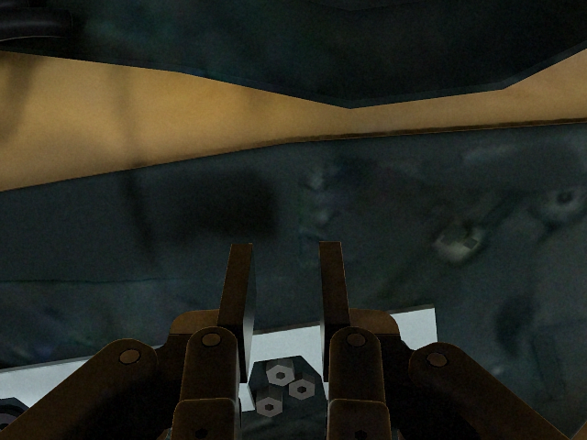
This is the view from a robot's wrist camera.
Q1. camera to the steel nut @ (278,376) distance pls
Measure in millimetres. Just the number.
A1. 274

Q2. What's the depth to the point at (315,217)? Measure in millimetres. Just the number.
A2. 235

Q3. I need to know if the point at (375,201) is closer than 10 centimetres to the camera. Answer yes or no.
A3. No

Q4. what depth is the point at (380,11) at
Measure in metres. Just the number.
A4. 0.198

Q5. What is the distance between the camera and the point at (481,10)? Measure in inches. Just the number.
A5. 7.5

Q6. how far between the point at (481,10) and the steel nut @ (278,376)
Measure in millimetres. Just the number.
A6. 188

